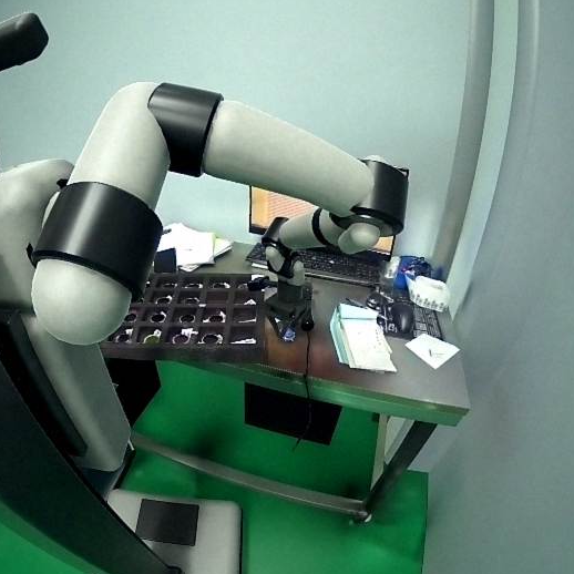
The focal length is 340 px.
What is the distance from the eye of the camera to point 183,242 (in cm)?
118.8

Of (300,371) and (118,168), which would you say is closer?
(118,168)

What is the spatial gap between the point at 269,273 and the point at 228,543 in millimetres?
886

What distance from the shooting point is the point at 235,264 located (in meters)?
1.122

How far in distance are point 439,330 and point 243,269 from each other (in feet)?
2.094

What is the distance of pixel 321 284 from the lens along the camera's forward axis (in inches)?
41.31

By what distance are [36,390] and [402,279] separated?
1016mm

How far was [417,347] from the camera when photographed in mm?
813

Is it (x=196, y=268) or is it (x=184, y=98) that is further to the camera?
(x=196, y=268)

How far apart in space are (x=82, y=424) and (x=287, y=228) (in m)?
0.432

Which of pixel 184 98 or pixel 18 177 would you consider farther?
pixel 184 98

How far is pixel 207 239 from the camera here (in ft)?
3.978

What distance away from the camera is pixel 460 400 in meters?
0.663

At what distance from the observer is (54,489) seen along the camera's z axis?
260 mm

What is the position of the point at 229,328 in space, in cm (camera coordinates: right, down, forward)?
(-13.1, 9.6, 76.1)

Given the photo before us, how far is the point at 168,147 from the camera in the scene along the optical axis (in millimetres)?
264

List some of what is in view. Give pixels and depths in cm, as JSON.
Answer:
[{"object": "black mouse", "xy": [400, 321], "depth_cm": 86.2}, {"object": "black watch tray", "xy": [222, 300], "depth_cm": 91.0}, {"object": "black keyboard", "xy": [357, 266], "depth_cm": 109.9}, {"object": "notebook", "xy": [349, 336], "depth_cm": 81.5}, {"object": "white paper sheet", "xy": [422, 345], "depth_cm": 82.0}]

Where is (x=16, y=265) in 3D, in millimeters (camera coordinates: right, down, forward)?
(-222, -20, 213)
